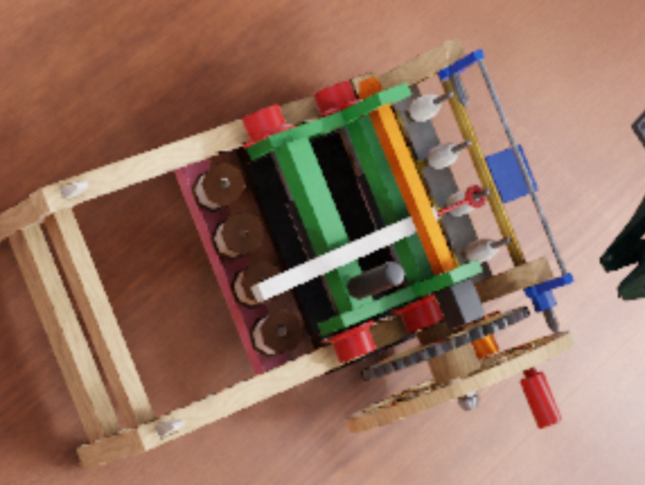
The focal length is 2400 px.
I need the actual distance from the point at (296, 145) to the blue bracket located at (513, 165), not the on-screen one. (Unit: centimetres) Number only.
17
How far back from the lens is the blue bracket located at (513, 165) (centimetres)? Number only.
153
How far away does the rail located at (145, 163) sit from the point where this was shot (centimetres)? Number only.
141
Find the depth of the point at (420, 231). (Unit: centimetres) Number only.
144
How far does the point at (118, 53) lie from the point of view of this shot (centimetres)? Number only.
154
